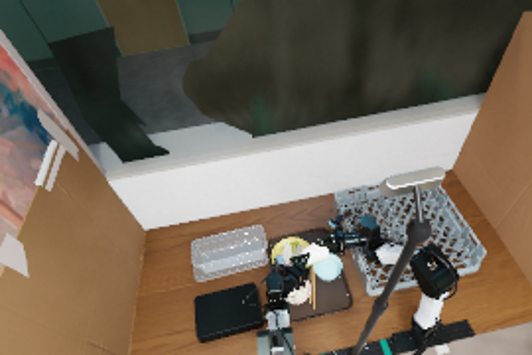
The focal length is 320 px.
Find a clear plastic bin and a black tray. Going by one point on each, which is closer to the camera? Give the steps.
Clear plastic bin: pixel (255, 247), depth: about 143.8 cm
Black tray: pixel (219, 318), depth: about 121.2 cm
Depths: 121.2 < 143.8
Closer: black tray
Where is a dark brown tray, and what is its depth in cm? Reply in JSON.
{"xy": [326, 296], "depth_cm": 128.0}
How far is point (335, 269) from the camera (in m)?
1.346
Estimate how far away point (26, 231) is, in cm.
81.2
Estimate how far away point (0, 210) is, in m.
0.752
